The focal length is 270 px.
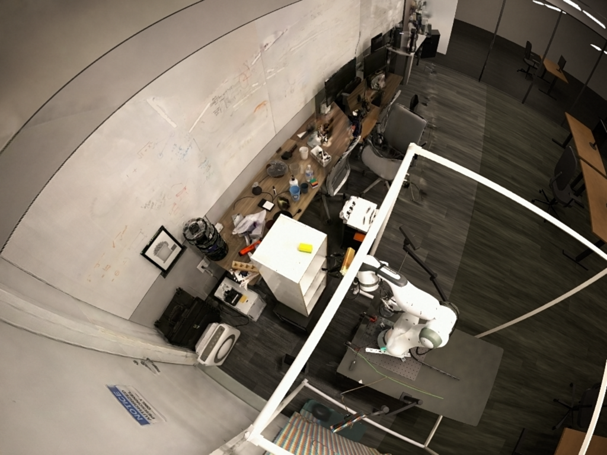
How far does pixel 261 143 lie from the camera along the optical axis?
2431 mm

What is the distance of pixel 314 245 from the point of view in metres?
1.418

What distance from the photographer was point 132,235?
1.528 metres

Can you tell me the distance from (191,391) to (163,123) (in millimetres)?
1858

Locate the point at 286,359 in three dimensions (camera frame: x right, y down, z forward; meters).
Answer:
(-0.169, 1.277, 2.376)

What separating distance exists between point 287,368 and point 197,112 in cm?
231.7

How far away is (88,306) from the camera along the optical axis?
1.289 m

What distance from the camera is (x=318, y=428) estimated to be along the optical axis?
5.798 ft

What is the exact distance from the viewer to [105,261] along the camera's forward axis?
1378 mm

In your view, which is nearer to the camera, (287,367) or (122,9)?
(122,9)

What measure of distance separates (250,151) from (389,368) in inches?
81.64

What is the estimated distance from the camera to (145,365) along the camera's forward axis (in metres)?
1.468

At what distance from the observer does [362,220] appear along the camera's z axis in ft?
7.668

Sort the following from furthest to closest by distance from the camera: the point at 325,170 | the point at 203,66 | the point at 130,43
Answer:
the point at 325,170
the point at 203,66
the point at 130,43

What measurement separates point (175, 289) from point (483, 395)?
2.606m

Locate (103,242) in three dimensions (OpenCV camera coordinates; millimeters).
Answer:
(-1219, 92, 1323)

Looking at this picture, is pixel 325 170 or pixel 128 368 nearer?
pixel 128 368
